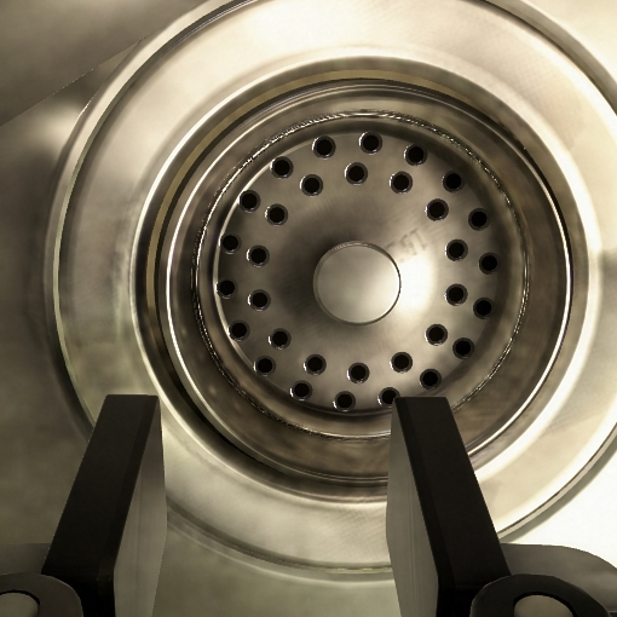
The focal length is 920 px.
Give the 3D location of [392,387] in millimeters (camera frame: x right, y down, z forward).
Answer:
(19, 18, 208)

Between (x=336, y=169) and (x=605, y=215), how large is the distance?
5.7 cm

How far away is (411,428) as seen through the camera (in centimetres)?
10.9

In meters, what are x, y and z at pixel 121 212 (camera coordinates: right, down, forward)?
(-0.036, -0.018, 0.176)

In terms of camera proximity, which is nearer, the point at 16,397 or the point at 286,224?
the point at 16,397

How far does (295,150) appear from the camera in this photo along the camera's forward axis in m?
0.199

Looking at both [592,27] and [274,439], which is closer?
[592,27]

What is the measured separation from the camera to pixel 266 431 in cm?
19.5

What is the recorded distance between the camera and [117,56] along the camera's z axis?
0.167 meters

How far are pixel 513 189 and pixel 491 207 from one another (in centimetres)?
1.1

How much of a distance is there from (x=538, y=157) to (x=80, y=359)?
0.316 ft

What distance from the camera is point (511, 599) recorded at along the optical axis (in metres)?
0.077

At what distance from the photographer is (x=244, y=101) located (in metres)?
0.174

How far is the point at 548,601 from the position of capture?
0.251ft

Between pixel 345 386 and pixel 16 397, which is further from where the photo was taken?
pixel 345 386

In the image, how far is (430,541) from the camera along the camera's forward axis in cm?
8.9

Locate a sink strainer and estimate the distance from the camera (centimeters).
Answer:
(267, 254), 20.3 centimeters
